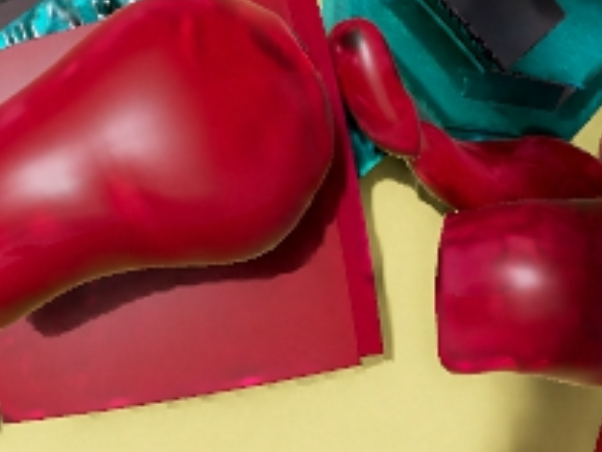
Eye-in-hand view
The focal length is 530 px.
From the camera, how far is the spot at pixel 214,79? 104 mm.
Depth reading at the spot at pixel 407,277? 198 mm.
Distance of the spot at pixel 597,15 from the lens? I'd say 175 mm.
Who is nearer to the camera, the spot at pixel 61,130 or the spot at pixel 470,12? The spot at pixel 61,130 is nearer the lens.
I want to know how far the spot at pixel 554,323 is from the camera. Looks like 152 mm.
